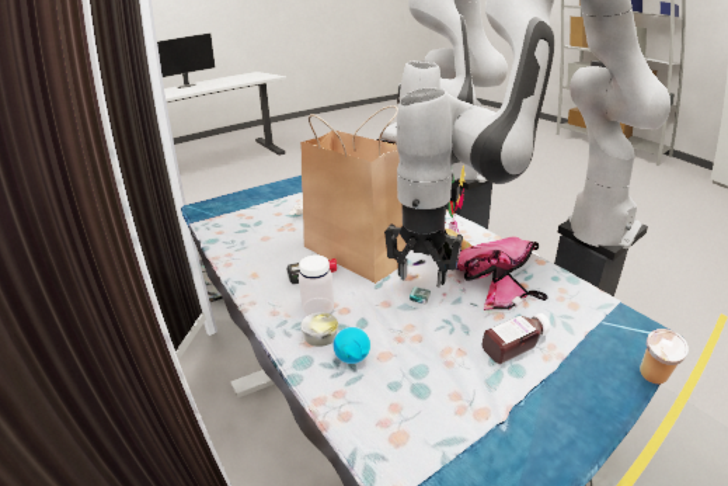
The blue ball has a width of 5 cm.
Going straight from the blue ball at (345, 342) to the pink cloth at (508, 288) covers 35 cm.
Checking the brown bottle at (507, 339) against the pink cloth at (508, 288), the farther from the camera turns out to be the pink cloth.
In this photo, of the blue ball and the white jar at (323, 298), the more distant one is the white jar.
